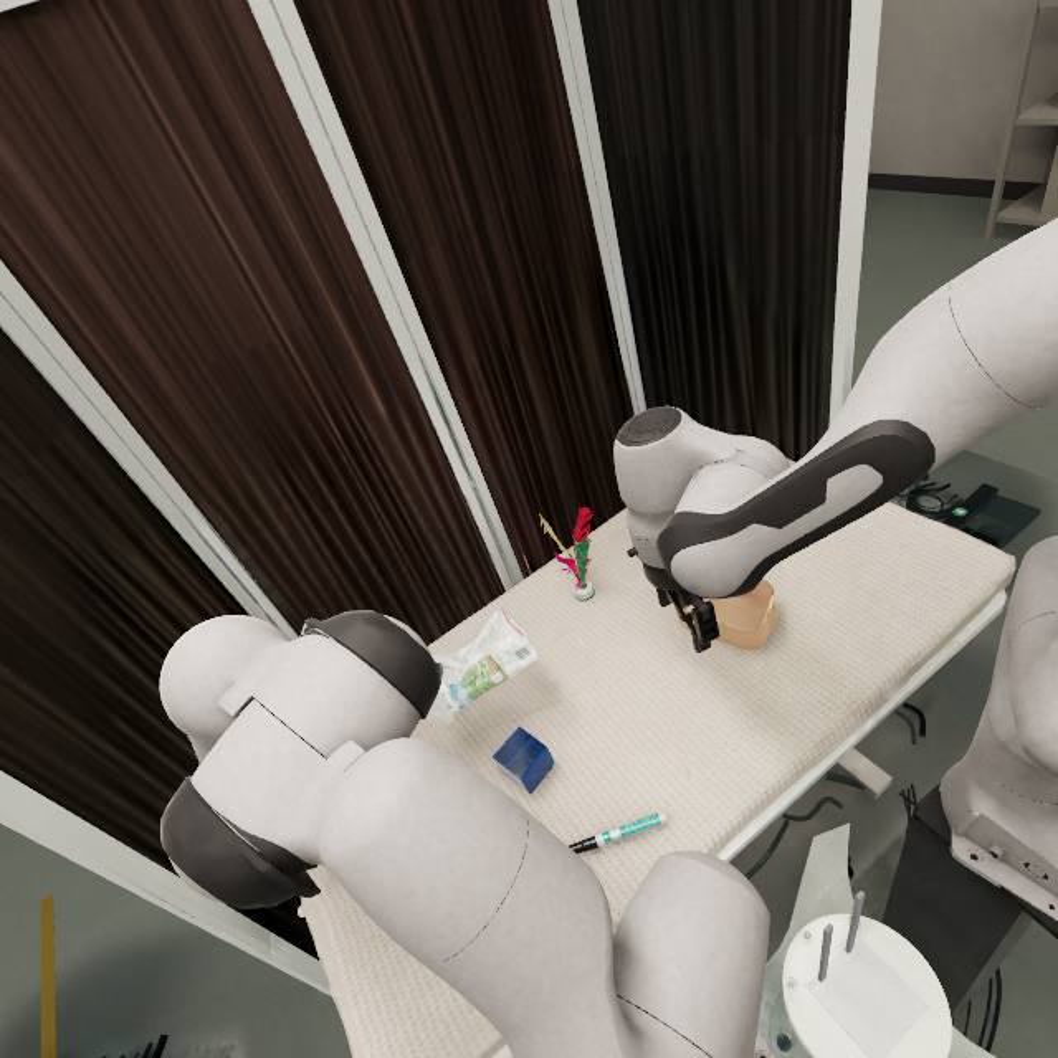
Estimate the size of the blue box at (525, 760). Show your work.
Real size ≈ 8.1 cm
Edges: (502, 744), (545, 775)
Apparent size = √((545 - 502)² + (775 - 744)²) = 53 px
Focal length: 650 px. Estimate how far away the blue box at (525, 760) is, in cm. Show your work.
Distance from the camera = focal length · real size / apparent size = 650 · 8.1 / 53 = 99.3 cm
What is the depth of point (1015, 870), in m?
0.749
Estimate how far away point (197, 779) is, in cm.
43.0
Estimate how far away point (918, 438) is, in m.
0.457
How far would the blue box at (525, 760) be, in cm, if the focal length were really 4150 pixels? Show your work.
Distance from the camera = focal length · real size / apparent size = 4150 · 8.1 / 53 = 634.2 cm
